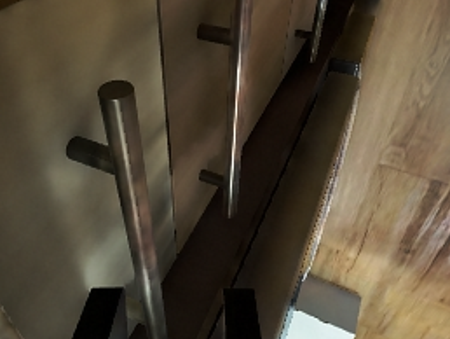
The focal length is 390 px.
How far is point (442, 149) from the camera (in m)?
0.923
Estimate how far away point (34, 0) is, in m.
0.124
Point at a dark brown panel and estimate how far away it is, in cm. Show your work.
Location: (267, 266)
Opposite edges: (265, 217), (315, 231)
Size in the image = √((315 - 265)² + (231 - 217)²) = 52 px
Actual size ≈ 4.8 cm
Distance = focal length · actual size / size in the image = 390 · 4.8 / 52 = 36.0 cm
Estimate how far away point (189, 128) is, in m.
0.275
